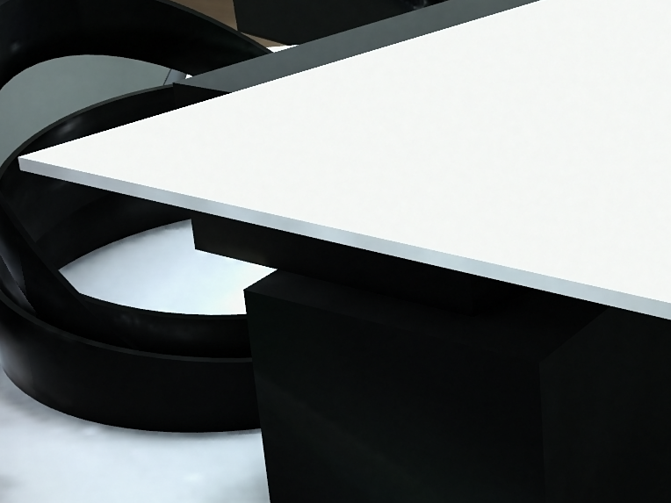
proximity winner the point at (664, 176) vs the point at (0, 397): The point at (664, 176).
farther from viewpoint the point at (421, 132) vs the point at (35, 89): The point at (35, 89).
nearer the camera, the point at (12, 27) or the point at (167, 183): The point at (167, 183).
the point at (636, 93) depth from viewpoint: 45 cm.
